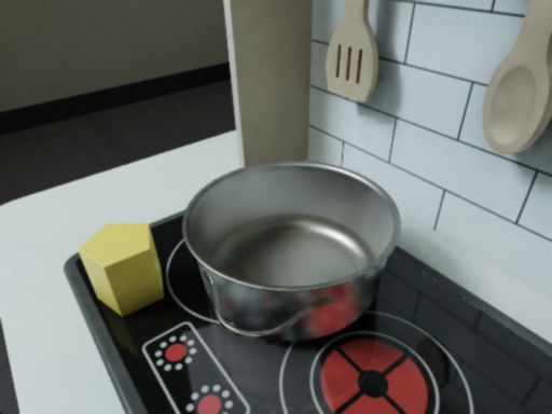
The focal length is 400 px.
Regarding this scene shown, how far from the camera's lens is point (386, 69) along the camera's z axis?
0.913ft

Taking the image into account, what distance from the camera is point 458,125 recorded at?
249 millimetres

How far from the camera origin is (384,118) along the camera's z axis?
295mm

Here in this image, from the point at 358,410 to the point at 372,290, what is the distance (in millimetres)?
58

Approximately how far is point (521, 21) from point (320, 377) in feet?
0.674

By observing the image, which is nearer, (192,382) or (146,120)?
(192,382)

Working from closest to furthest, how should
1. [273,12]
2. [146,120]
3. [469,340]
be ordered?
[469,340] → [273,12] → [146,120]

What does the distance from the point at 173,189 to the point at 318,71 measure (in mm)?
161

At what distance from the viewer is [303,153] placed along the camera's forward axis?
0.382 metres

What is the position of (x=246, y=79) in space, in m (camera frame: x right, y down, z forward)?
(-0.023, -0.099, 0.308)

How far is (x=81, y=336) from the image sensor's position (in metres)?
0.226

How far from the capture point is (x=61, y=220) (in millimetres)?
320

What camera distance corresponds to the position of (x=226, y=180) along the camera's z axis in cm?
26.0

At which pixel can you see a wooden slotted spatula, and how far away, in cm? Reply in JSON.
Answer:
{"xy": [355, 68], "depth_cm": 27.1}

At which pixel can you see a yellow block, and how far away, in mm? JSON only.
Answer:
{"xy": [128, 268], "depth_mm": 219}

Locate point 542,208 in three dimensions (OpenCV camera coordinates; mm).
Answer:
(151, 1, 225)

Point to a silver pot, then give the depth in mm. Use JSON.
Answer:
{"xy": [284, 248], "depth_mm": 277}

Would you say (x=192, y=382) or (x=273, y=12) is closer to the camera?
(x=192, y=382)

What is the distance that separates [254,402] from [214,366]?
0.030m

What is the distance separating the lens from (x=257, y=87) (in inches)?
12.49
